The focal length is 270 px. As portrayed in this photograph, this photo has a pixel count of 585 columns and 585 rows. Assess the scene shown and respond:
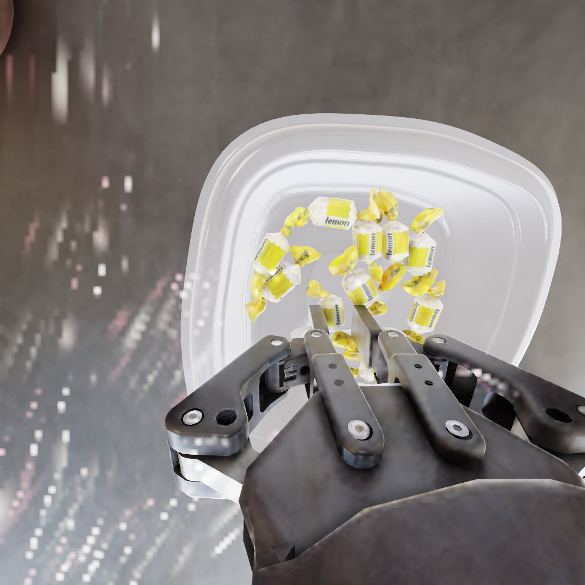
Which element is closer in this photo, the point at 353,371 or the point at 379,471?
the point at 379,471

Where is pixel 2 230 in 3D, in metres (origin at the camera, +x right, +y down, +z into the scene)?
(-0.146, -0.031, 0.138)

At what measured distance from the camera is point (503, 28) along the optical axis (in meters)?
0.140

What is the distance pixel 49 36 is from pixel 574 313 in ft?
1.185

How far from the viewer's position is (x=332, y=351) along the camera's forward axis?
0.110 m

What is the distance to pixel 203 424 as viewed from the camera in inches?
2.98

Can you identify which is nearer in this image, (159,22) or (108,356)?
(159,22)

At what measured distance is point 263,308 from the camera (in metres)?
0.156

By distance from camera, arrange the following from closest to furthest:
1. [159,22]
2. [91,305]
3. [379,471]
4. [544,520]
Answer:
1. [544,520]
2. [379,471]
3. [159,22]
4. [91,305]

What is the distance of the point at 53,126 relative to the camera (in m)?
0.127

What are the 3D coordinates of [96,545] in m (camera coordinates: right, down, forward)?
(-0.160, 0.206, 0.222)

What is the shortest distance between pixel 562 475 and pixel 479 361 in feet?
0.144

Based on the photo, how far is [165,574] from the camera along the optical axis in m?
0.247

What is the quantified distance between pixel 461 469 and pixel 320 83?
0.544 ft

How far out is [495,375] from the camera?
9.8 centimetres

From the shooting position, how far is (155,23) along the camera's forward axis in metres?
0.120

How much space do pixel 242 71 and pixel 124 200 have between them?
86 millimetres
